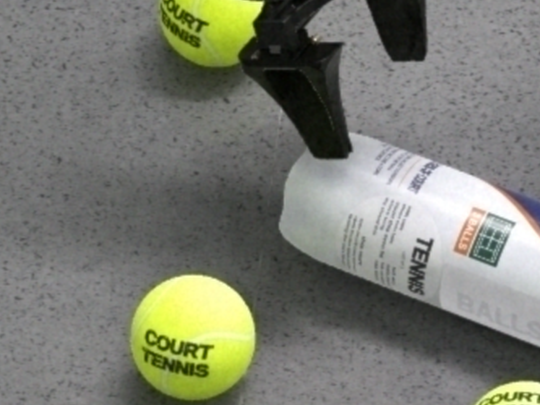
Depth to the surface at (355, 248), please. 2.05 m
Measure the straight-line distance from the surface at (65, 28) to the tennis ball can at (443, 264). 0.32 m
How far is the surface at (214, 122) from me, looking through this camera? 2.17 m
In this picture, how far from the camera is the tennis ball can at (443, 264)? 2.02 m
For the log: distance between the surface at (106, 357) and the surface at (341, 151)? 0.18 m
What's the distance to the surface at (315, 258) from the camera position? 2.08 m
